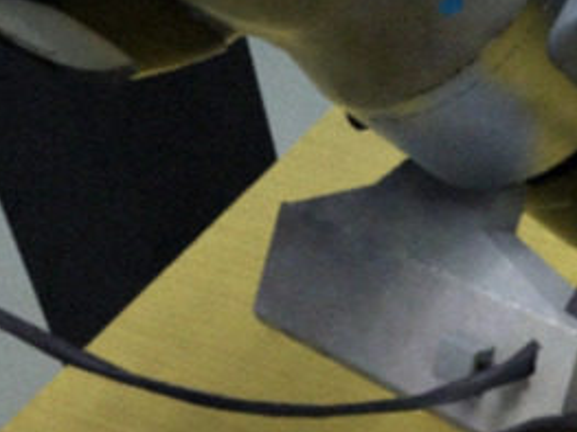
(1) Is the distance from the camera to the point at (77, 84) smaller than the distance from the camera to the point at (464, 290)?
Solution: Nope
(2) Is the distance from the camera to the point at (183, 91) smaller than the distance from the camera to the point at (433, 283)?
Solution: Nope
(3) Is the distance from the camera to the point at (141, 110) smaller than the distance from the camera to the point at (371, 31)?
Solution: Nope
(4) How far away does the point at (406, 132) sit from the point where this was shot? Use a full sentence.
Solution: In camera coordinates, the point at (406, 132) has a depth of 44.7 centimeters.
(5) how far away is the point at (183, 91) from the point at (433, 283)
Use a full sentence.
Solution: The direct distance between the point at (433, 283) and the point at (183, 91) works out to 50.2 centimeters.
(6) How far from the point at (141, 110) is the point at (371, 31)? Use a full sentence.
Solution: In the real scene, the point at (371, 31) and the point at (141, 110) are separated by 51.4 centimeters, point to point.
